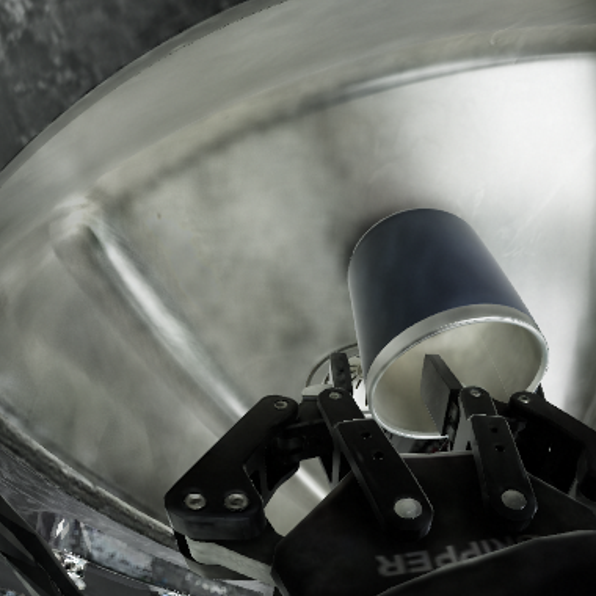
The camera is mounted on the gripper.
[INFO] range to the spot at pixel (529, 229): 8 inches
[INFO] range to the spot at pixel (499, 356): 7 inches
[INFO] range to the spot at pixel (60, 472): 5 inches
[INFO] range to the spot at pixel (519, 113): 6 inches
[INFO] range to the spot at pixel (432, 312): 5 inches
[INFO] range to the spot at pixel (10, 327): 6 inches
